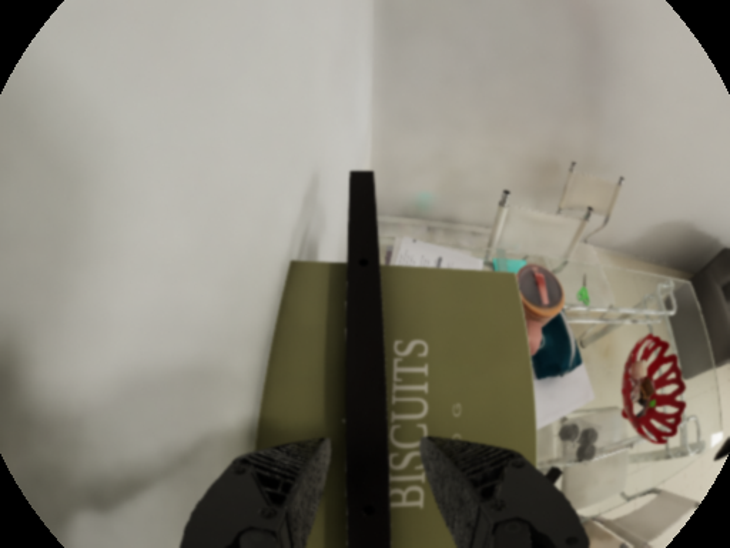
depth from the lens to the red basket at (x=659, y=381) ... 46.3 cm
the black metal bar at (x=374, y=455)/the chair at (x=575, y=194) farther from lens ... the chair
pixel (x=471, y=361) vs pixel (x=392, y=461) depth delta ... 3.8 cm
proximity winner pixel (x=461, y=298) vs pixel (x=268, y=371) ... pixel (x=268, y=371)
